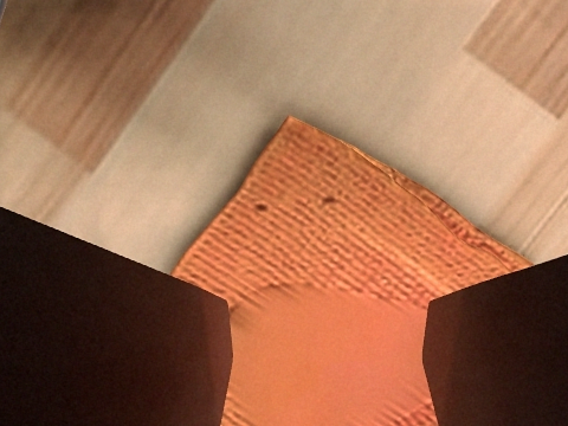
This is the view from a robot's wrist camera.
From where the picture was taken, the spot at (246, 167) is about 5.5 inches away.
From the look of it, the spot at (472, 155) is 5.2 inches from the camera.
Relative to the camera, the spot at (540, 24) sits at a depth of 5.1 inches.
The spot at (214, 189) is at a depth of 5.5 inches.
The direct distance between the spot at (246, 167) and the spot at (331, 111) works out to 1.1 inches.
In camera coordinates, the spot at (104, 174) has a depth of 5.7 inches.
The spot at (331, 102) is at a depth of 5.3 inches.
